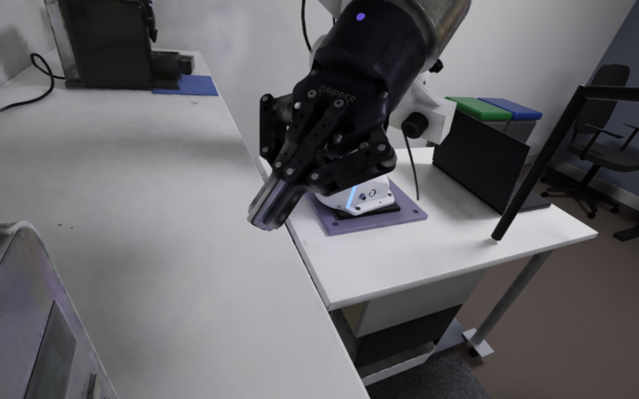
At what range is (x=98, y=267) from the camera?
383mm

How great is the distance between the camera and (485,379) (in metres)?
1.263

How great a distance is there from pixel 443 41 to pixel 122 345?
0.402 meters

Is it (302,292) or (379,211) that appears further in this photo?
(379,211)

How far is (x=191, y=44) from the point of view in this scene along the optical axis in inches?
62.17

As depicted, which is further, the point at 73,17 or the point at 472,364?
the point at 472,364

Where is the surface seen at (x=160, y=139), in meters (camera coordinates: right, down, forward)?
(-0.368, -0.140, 0.702)

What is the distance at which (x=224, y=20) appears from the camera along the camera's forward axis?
1575mm

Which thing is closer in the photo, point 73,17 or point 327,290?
point 327,290

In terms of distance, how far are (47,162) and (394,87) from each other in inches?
25.89

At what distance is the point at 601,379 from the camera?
1.339 m

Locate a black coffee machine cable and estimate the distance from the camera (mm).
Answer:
(46, 65), 830 mm

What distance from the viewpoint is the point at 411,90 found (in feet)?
0.891

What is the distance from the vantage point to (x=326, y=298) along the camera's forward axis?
23.11 inches

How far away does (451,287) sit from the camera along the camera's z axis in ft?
2.885

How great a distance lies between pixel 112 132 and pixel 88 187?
0.240 meters

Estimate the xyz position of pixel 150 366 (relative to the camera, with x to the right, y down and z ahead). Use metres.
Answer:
(-0.165, 0.163, 0.296)

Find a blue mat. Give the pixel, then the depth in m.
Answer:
(206, 85), 1.098 m

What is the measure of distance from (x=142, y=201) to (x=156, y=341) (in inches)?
10.60
